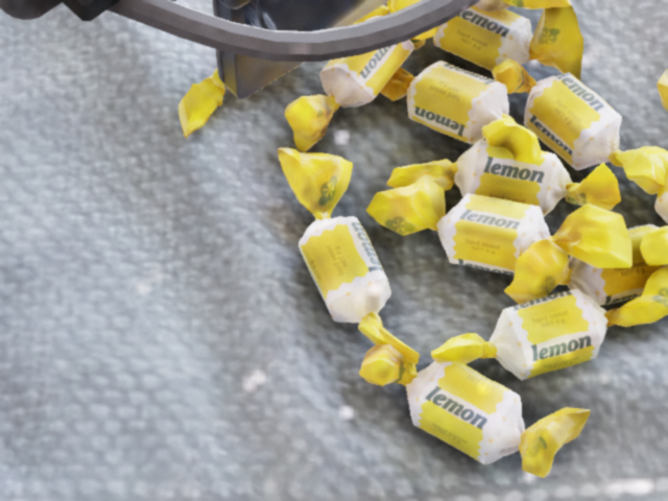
the sweet at (323, 180) z-depth (centimeters):
40.1
measured depth of point (613, 342) (centimeters):
39.1
camera-to-point (22, 317) distance (centimeters):
39.4
camera range to point (18, 348) (centimeters):
39.0
